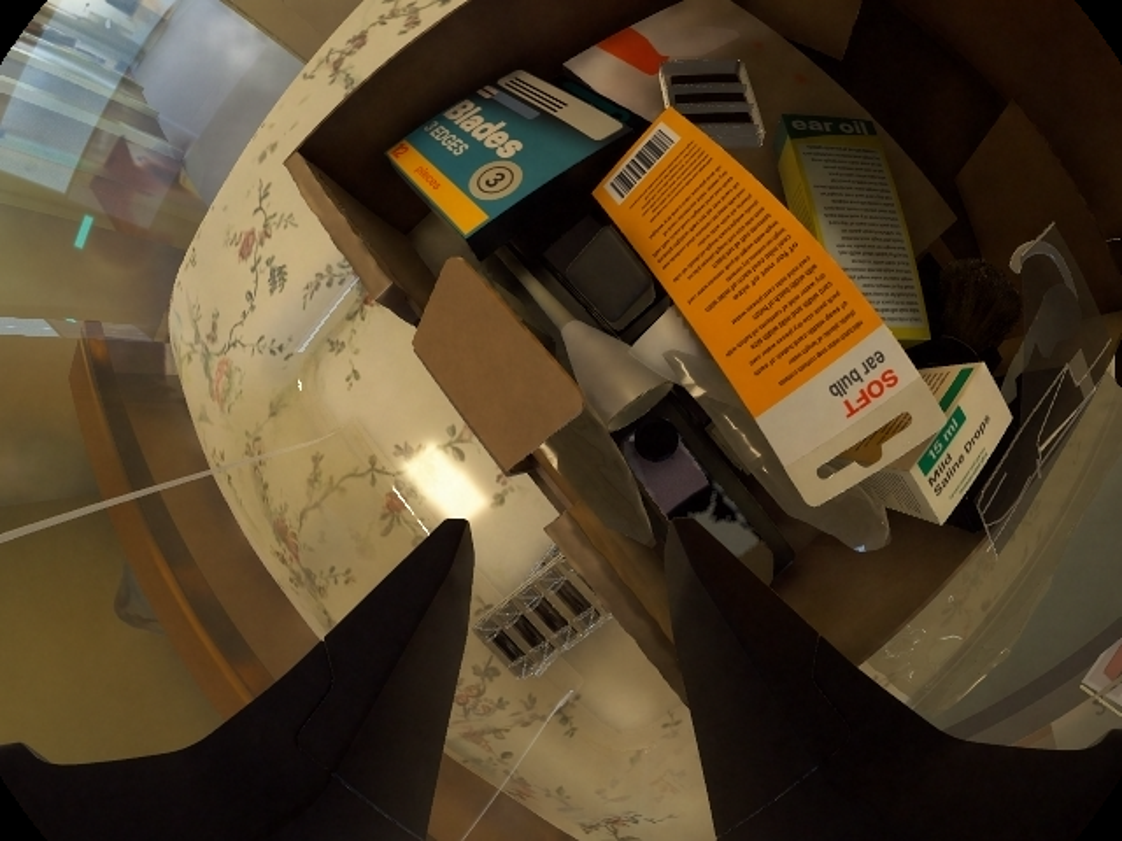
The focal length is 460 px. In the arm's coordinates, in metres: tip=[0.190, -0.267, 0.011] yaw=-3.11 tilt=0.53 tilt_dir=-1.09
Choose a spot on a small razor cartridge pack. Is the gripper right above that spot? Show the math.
Small razor cartridge pack: at (723, 111)
Going straight down, the gripper lands at: (622, 476)
Error right in the picture ~ 0.049 m
Error up in the picture ~ 0.166 m
Picture right, in the arm's axes = (cos(yaw), sin(yaw)) = (cos(-3.11), sin(-3.11)) = (-1.000, -0.032)
Picture up, in the arm's axes = (-sin(yaw), cos(yaw)) = (0.032, -1.000)
Move = error right * picture right + error up * picture up = 0.049 * (-1.000, -0.032) + 0.166 * (0.032, -1.000) = (-0.044, -0.168) m
New position = tip + move = (0.190, -0.267) + (-0.044, -0.168) = (0.146, -0.435) m
Length of the move = sqrt((-0.044)**2 + (-0.168)**2) = 0.174 m
Lined up (within 0.02 m)? 0.174 >= 0.02, so no
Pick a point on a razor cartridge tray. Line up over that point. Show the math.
Razor cartridge tray: at (568, 603)
Going straight down, the gripper lands at: (622, 476)
Error right in the picture ~ -0.027 m
Error up in the picture ~ -0.067 m
Picture right, in the arm's axes = (cos(yaw), sin(yaw)) = (cos(-3.11), sin(-3.11)) = (-1.000, -0.032)
Picture up, in the arm's axes = (-sin(yaw), cos(yaw)) = (0.032, -1.000)
Move = error right * picture right + error up * picture up = -0.027 * (-1.000, -0.032) + (-0.067) * (0.032, -1.000) = (0.025, 0.068) m
New position = tip + move = (0.190, -0.267) + (0.025, 0.068) = (0.215, -0.199) m
Length of the move = sqrt(0.025**2 + 0.068**2) = 0.072 m
Lined up already (within 0.02 m)? 0.072 >= 0.02, so no
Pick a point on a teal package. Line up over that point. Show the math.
Teal package: at (523, 155)
Going straight down, the gripper lands at: (622, 476)
Error right in the picture ~ -0.036 m
Error up in the picture ~ 0.126 m
Picture right, in the arm's axes = (cos(yaw), sin(yaw)) = (cos(-3.11), sin(-3.11)) = (-1.000, -0.032)
Picture up, in the arm's axes = (-sin(yaw), cos(yaw)) = (0.032, -1.000)
Move = error right * picture right + error up * picture up = -0.036 * (-1.000, -0.032) + 0.126 * (0.032, -1.000) = (0.040, -0.125) m
New position = tip + move = (0.190, -0.267) + (0.040, -0.125) = (0.230, -0.392) m
Length of the move = sqrt(0.040**2 + (-0.125)**2) = 0.131 m
Lined up already (within 0.02 m)? 0.131 >= 0.02, so no
